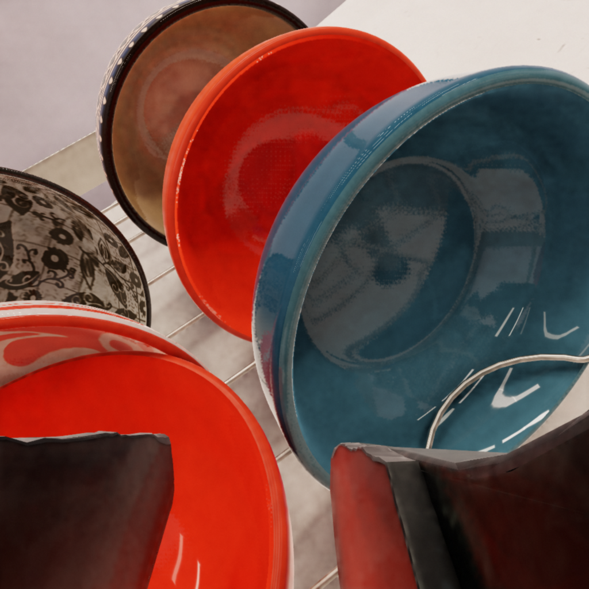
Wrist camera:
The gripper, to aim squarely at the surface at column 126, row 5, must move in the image up.
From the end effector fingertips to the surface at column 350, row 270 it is 3.0 inches.
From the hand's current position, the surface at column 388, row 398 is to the right.
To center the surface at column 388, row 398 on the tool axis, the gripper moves 1.5 inches right and 1.8 inches down.
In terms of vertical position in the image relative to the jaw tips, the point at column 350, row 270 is further up.
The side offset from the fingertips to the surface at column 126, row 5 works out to 4.7 inches left.
